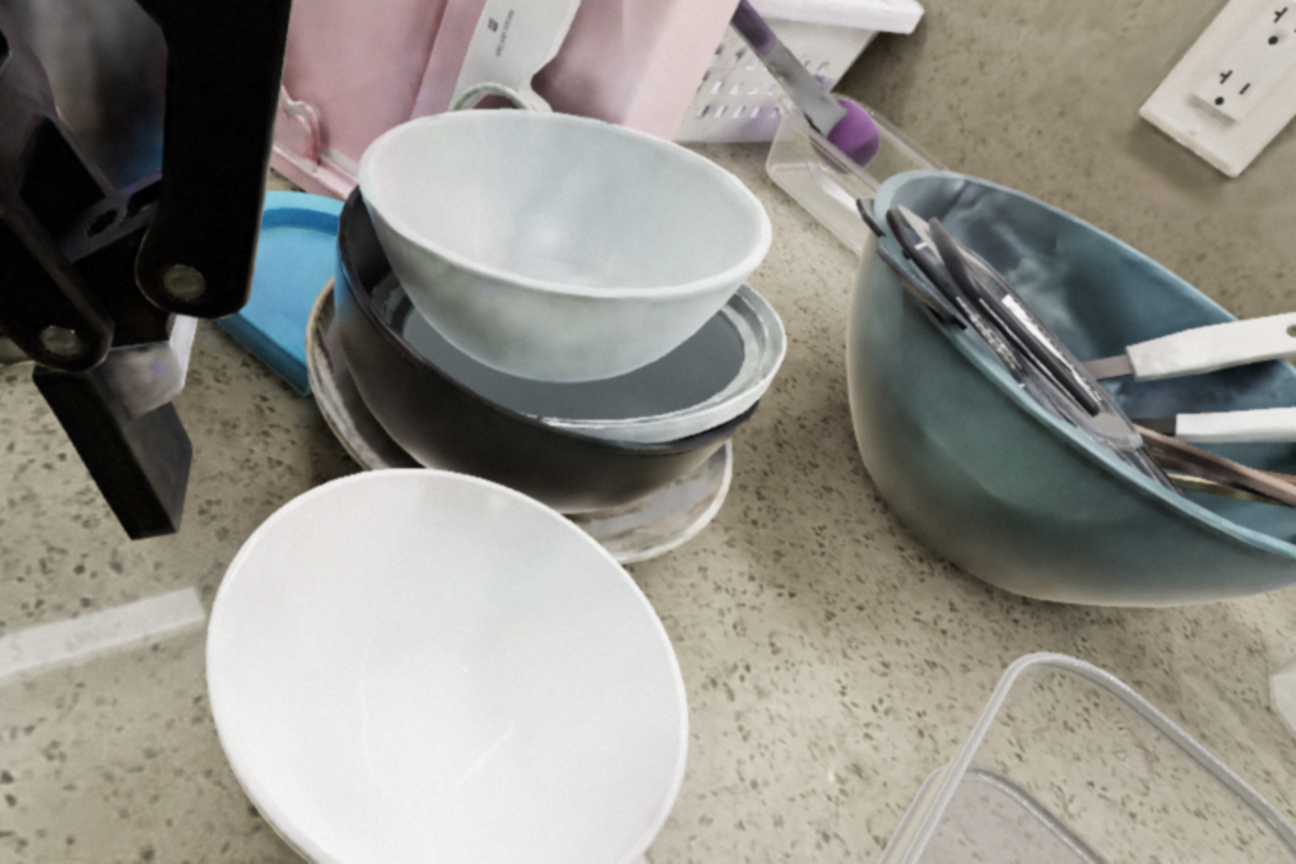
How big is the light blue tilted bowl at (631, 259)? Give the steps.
Physical span ≈ 12.3 cm
Opposite edges: (369, 216), (745, 279)
Span in the image = √((745 - 369)² + (279 - 216)²) = 381 px
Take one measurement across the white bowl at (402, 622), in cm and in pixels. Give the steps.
Physical span ≈ 12.6 cm
Opposite edges: (206, 666), (678, 666)
Span in the image = 678 - 206 = 472 px
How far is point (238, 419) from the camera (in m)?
0.357
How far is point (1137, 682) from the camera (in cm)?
44.5
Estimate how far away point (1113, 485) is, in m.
0.351
